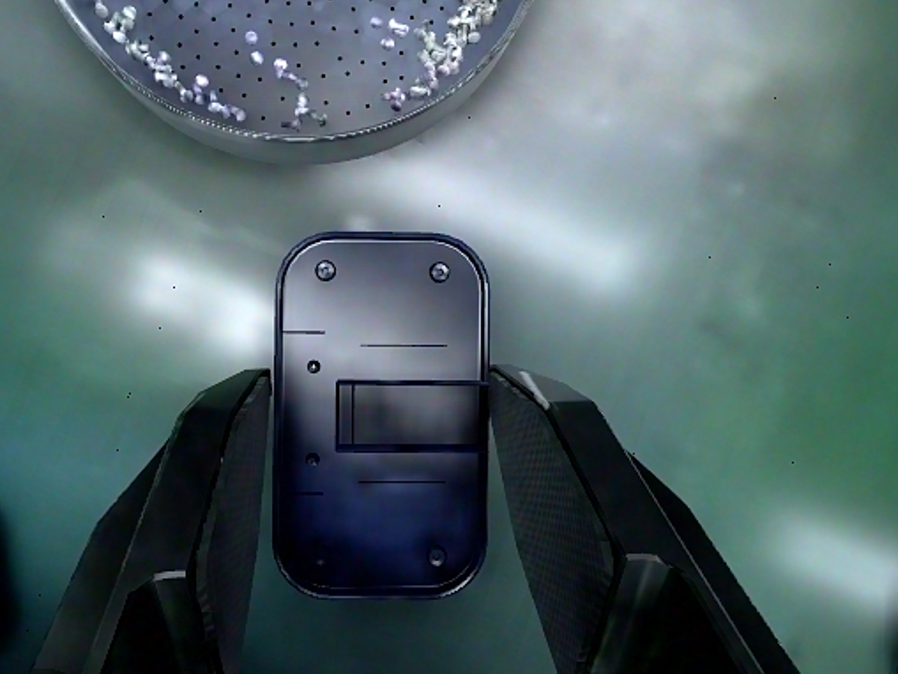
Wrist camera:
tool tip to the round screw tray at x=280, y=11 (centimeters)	9
